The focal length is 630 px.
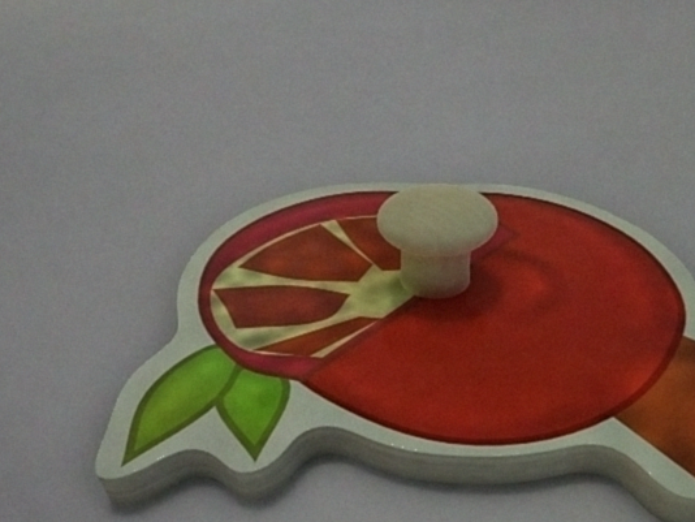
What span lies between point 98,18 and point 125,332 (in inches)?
7.08

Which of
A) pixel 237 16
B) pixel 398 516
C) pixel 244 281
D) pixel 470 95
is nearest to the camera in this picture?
pixel 398 516

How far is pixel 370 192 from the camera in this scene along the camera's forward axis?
0.312 feet

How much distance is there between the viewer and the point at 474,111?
13.4 cm

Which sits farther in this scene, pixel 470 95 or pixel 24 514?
pixel 470 95

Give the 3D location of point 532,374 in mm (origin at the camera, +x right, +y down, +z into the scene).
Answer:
(18, 11, 59)

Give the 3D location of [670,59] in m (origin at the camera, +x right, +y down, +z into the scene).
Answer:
(0.077, -0.046, 0.157)

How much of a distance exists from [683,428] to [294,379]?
0.035 metres

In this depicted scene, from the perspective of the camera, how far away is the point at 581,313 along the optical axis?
0.067m

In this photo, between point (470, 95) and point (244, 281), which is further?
point (470, 95)

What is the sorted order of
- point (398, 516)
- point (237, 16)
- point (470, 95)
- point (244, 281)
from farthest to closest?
point (237, 16)
point (470, 95)
point (244, 281)
point (398, 516)

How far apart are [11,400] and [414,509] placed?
0.044 metres

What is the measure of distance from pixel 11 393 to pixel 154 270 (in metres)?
0.026

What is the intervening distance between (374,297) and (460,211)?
13 mm

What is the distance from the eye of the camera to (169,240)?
0.094 meters

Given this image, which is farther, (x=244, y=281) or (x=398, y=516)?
(x=244, y=281)

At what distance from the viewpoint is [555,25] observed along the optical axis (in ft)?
0.622

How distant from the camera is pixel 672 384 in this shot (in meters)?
0.056

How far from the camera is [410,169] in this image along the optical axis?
0.111m

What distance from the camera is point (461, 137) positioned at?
122 millimetres

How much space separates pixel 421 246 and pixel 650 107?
0.290 ft

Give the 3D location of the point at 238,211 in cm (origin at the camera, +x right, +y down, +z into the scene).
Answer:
(-1.6, -0.7, 10.1)

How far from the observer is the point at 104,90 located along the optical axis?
159mm
